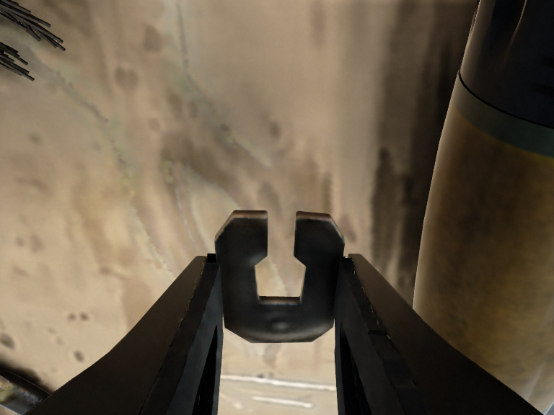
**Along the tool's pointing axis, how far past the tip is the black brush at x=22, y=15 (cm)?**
2.2 centimeters in the pointing direction.

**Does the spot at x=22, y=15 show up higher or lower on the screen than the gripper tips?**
The spot at x=22, y=15 is higher in the 2D image.

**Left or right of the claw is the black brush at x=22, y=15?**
Easy: left.

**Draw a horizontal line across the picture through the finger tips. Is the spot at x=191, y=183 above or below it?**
In the picture, the spot at x=191, y=183 is above the finger tips.

